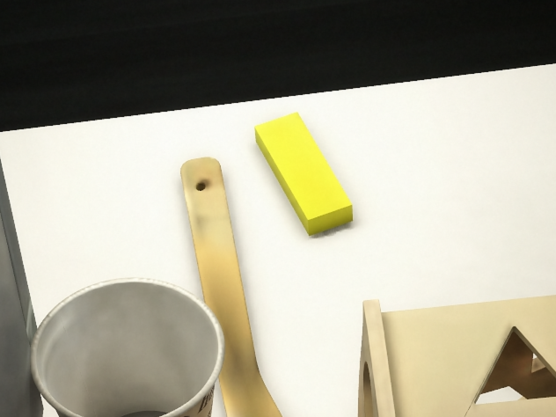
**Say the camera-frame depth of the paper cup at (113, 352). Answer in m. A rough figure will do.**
Approx. 1.2 meters

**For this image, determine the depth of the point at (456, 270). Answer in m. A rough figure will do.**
Approx. 1.3 meters

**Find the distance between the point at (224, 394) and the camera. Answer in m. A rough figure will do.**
Approx. 1.2 meters

